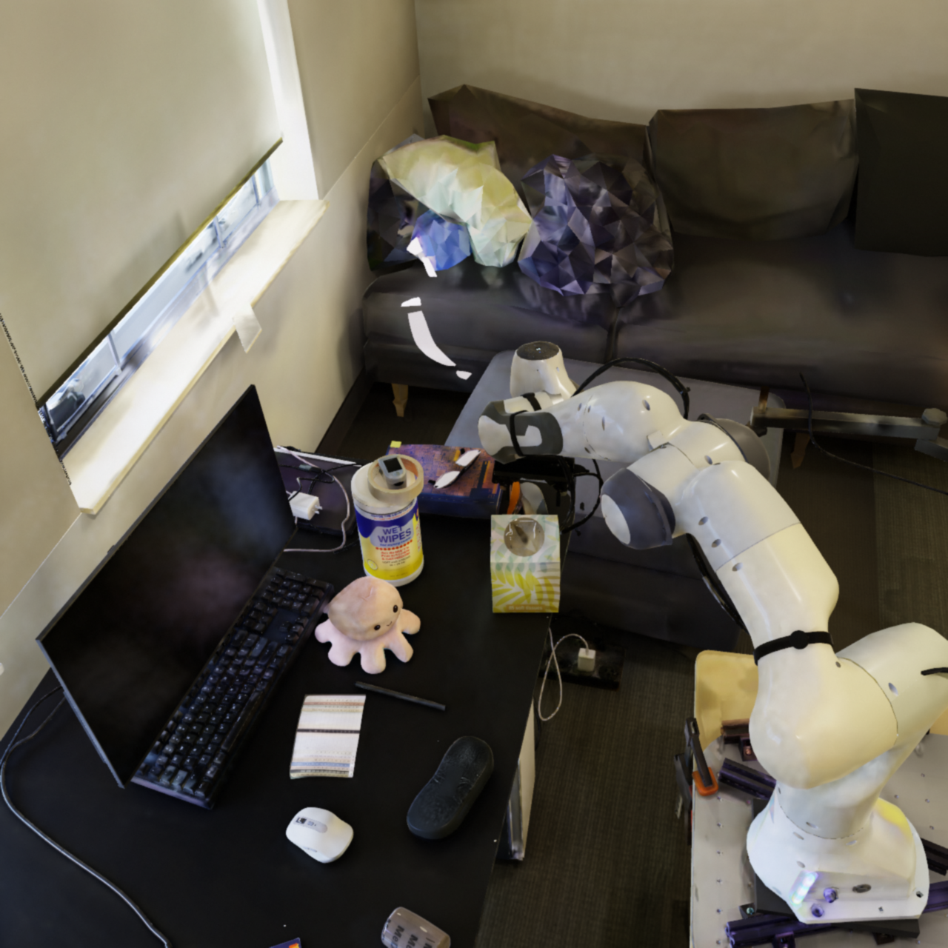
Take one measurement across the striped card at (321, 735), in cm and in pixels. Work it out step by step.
Physical size ≈ 10.0 cm
Edge pixels: (296, 731), (358, 741)
Size in the image = √((358 − 296)² + (741 − 731)²) = 63 px
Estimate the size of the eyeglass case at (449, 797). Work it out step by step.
Physical size ≈ 16.6 cm
Edge pixels: (421, 839), (486, 742)
Size in the image = √((486 − 421)² + (839 − 742)²) = 117 px
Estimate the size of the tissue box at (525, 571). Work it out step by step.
Physical size ≈ 16.7 cm
Edge pixels: (525, 514), (525, 612)
Size in the image = 612 − 514 = 98 px
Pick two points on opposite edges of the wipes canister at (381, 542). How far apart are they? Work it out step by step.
Physical size ≈ 10.5 cm
Edge pixels: (360, 545), (421, 538)
Size in the image = √((421 − 360)² + (545 − 538)²) = 61 px
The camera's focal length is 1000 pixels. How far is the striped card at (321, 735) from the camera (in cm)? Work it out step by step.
Depth = focal length × physical size / size in the image = 1000 × 10.0 / 63 = 158.7 cm
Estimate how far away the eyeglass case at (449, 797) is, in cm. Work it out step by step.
Depth = focal length × physical size / size in the image = 1000 × 16.6 / 117 = 141.9 cm
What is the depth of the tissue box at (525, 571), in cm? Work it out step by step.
Depth = focal length × physical size / size in the image = 1000 × 16.7 / 98 = 170.4 cm
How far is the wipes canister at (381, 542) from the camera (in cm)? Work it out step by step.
Depth = focal length × physical size / size in the image = 1000 × 10.5 / 61 = 172.1 cm
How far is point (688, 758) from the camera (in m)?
1.49
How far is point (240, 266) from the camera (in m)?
2.51
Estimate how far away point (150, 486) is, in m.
2.12
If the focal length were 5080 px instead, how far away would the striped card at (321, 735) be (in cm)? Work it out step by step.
Depth = focal length × physical size / size in the image = 5080 × 10.0 / 63 = 806.3 cm
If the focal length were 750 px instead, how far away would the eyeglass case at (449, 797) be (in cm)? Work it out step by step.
Depth = focal length × physical size / size in the image = 750 × 16.6 / 117 = 106.4 cm
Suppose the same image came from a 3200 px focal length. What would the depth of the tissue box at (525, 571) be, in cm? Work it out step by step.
Depth = focal length × physical size / size in the image = 3200 × 16.7 / 98 = 545.3 cm
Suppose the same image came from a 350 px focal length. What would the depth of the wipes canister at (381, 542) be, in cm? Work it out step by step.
Depth = focal length × physical size / size in the image = 350 × 10.5 / 61 = 60.2 cm
